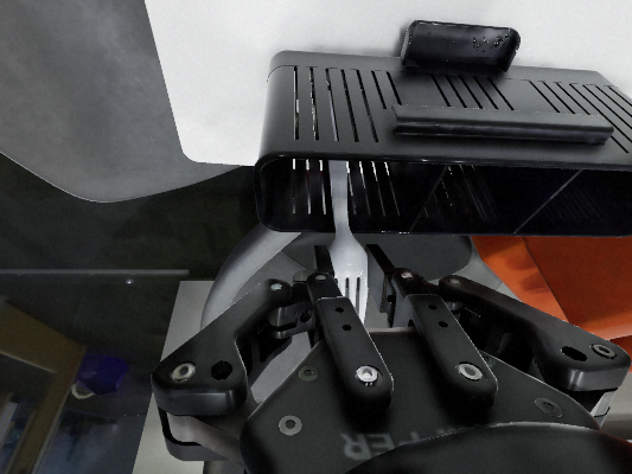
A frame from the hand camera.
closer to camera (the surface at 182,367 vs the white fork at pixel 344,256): the surface at 182,367
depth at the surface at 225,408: 7.4 cm
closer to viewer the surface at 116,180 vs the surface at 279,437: the surface at 279,437
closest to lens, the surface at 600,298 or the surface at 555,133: the surface at 555,133
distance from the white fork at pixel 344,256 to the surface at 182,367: 10.2 cm
